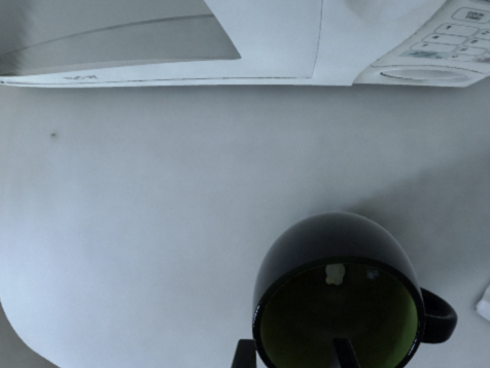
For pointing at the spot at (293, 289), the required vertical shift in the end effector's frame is down.
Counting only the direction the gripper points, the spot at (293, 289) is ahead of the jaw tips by 11.3 cm.
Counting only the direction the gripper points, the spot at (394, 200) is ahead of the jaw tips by 12.4 cm.
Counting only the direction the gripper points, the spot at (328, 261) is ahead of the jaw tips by 2.0 cm.
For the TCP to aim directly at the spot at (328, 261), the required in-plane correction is 1.5 cm to the right and 3.7 cm up.
